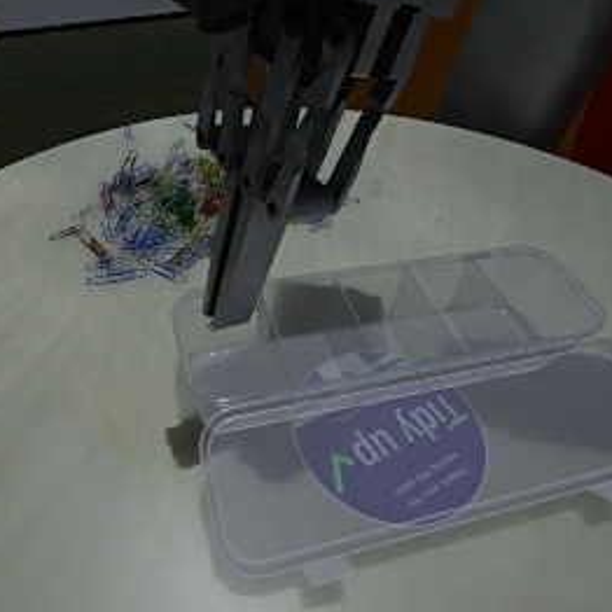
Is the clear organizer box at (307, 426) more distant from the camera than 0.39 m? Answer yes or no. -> no
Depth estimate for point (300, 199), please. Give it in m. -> 0.173
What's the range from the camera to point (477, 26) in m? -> 0.652
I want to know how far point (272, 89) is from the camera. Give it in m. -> 0.160
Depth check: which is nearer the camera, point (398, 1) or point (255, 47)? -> point (398, 1)
